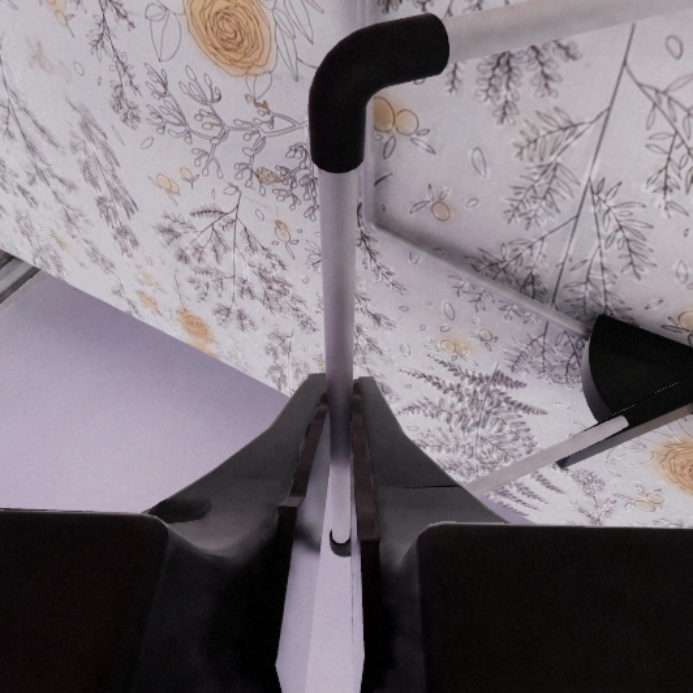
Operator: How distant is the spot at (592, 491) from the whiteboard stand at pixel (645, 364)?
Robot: Around 13 centimeters, point to point.
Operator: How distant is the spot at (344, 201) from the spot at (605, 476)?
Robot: Around 28 centimeters, point to point.
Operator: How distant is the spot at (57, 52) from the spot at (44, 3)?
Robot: Around 2 centimeters, point to point.
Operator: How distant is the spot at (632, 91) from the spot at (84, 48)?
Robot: Around 23 centimeters, point to point.
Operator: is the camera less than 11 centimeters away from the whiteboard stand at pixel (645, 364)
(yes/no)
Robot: No
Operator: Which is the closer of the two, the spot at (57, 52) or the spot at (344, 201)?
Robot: The spot at (344, 201) is closest.
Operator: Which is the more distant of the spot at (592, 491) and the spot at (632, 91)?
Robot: The spot at (592, 491), I'd say.
